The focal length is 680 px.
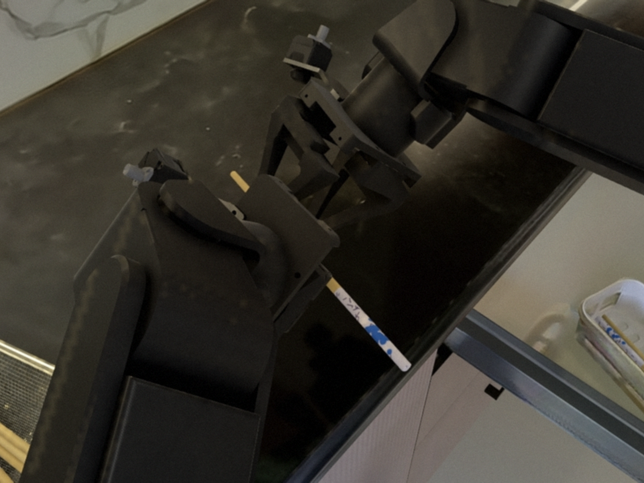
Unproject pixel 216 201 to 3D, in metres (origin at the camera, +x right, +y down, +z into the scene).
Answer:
(-0.054, -0.020, 0.352)

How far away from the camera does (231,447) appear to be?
0.27 metres

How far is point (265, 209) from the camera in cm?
40.9

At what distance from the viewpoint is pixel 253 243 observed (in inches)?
13.40

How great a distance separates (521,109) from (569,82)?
31 mm

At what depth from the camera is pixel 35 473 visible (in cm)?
25.0

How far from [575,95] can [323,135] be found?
178 mm

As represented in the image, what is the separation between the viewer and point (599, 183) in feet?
3.29

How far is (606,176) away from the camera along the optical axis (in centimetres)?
42.3

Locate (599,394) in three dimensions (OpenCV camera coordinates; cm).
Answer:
(29.2, 16.1, 70.6)

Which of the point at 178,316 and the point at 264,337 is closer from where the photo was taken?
the point at 178,316

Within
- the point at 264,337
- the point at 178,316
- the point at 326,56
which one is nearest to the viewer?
the point at 178,316

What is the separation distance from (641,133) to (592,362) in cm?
50.3

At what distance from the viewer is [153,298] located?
0.863 ft

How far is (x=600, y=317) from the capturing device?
0.83 metres

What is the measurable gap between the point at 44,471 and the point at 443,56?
1.080ft

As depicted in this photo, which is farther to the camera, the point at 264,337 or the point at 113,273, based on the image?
the point at 264,337
